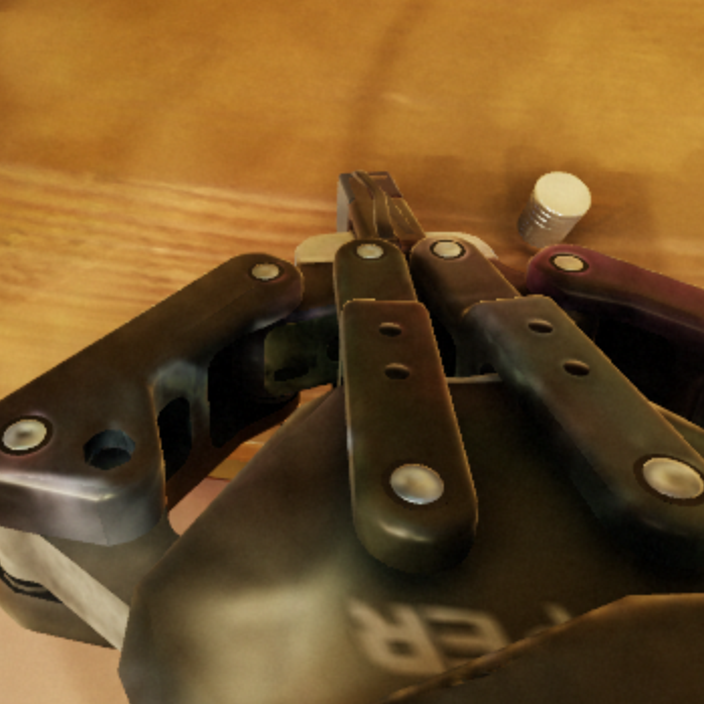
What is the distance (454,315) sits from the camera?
0.116m

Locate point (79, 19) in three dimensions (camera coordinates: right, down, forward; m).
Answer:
(-0.077, -0.094, 0.192)

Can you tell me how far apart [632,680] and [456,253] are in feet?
0.299

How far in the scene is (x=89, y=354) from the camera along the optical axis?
0.327 feet

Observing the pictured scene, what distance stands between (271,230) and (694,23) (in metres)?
0.139

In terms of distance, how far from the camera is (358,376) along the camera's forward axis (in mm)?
93

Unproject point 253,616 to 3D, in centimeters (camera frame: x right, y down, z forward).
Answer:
(-1.0, 2.3, 7.4)

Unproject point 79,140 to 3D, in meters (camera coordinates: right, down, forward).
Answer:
(-0.069, -0.054, 0.178)

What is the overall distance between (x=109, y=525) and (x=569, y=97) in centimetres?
16.7

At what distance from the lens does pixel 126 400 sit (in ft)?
0.304

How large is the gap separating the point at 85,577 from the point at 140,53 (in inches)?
6.00

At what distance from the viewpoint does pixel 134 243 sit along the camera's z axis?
0.557 ft

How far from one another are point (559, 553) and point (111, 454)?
0.049 metres

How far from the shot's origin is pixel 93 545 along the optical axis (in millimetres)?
86

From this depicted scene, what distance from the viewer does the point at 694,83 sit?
0.680ft

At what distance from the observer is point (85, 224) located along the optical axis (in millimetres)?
170

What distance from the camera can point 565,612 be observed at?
7.7 centimetres
